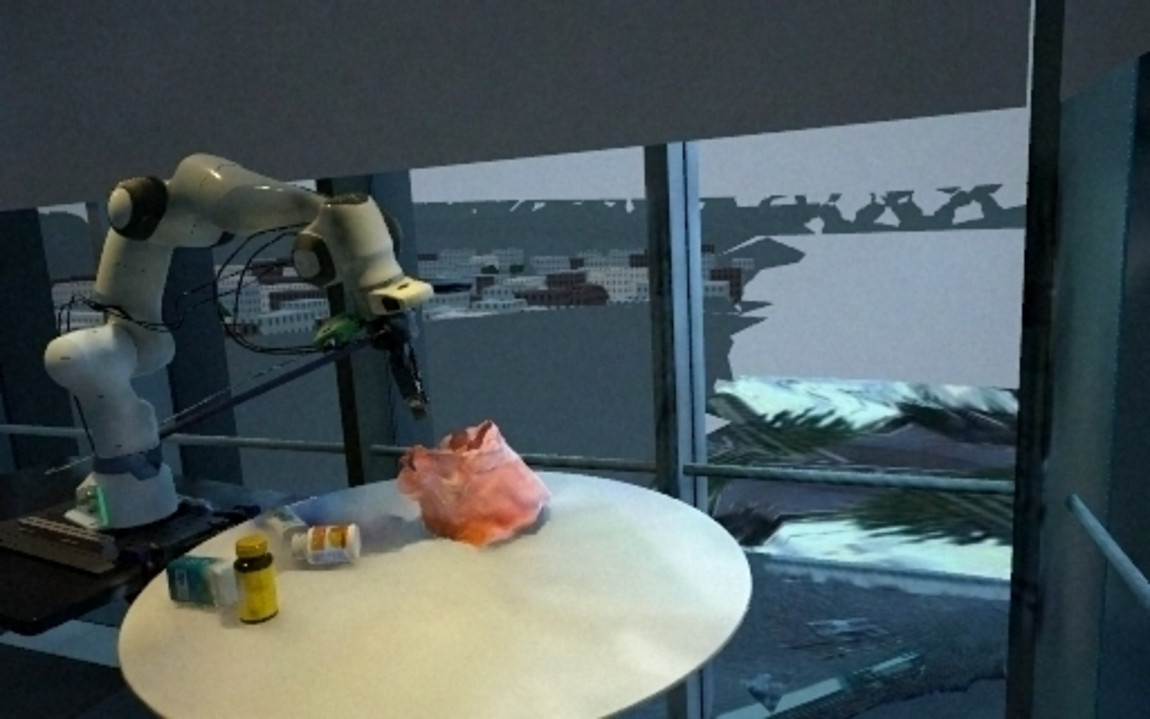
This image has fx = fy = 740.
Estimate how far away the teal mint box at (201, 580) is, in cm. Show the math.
Physical size: about 6.3 cm
Opposite edges: (200, 604), (204, 557)
Apparent size = sqrt((204 - 200)^2 + (604 - 557)^2) = 47 px
Depth = focal length * physical size / apparent size = 740 * 6.3 / 47 = 99.2 cm
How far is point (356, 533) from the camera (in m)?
1.16
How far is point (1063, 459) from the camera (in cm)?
164.3
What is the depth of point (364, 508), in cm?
139.4
